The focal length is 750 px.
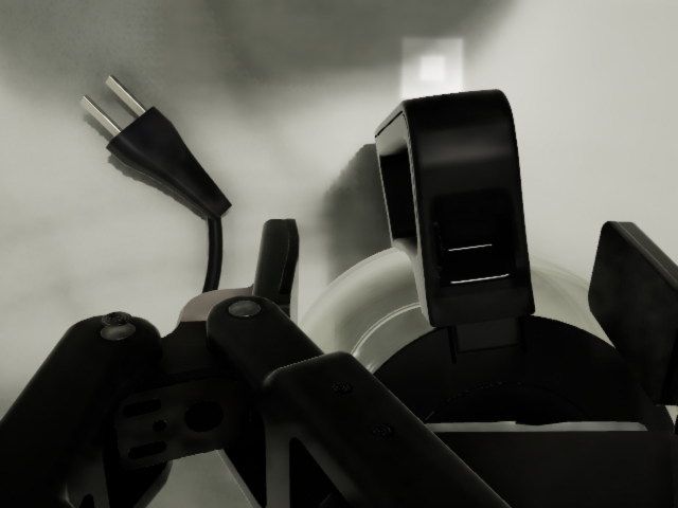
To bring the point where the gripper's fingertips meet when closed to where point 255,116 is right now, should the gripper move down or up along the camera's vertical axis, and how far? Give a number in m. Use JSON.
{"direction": "up", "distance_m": 0.050}

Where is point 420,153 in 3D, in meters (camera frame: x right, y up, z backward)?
(0.020, 0.024, -0.181)

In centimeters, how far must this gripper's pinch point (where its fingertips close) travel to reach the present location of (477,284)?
2.3

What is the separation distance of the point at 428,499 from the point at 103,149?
0.234m

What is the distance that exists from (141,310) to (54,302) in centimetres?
3.2

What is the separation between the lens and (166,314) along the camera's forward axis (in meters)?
0.282

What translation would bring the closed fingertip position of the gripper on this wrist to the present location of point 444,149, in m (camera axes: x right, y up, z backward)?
(0.002, 0.024, -0.013)

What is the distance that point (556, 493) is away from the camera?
84 millimetres

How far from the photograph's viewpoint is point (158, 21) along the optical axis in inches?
10.85

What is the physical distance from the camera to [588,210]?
0.286 meters

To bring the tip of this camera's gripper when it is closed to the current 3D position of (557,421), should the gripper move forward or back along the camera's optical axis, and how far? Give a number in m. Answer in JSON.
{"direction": "forward", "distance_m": 0.026}

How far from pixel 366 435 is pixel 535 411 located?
0.123m

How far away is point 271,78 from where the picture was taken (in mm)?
278

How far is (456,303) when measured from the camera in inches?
7.31

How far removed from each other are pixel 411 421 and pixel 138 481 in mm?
51

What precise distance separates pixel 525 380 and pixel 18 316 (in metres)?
0.190

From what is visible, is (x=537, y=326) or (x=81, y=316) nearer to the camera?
(x=537, y=326)

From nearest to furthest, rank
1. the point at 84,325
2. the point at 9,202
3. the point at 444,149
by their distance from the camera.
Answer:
the point at 84,325
the point at 444,149
the point at 9,202

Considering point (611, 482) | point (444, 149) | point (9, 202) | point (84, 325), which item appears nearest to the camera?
point (611, 482)

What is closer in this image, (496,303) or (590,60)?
(496,303)

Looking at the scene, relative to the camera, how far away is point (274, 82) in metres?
0.279

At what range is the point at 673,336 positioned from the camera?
12.9 cm

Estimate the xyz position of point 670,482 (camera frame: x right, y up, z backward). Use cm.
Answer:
(3.9, -2.7, -8.7)

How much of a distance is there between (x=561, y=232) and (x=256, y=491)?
0.205 m

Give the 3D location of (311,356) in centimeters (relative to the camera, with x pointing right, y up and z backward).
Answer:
(-0.4, -1.4, -10.3)

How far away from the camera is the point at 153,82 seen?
27.7cm
